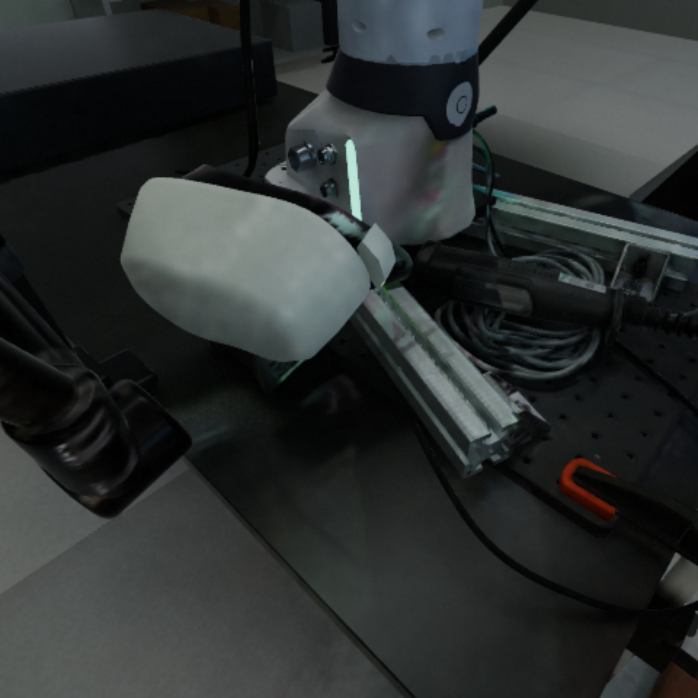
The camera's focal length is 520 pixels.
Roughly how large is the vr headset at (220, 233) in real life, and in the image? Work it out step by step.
Real size: about 15.4 cm
Edges: (149, 179), (343, 326)
Size in pixels = sqrt((343 - 149)^2 + (326 - 179)^2) = 243 px
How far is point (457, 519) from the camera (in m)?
0.328
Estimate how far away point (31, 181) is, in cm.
66.8
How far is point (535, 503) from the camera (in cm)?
33.7
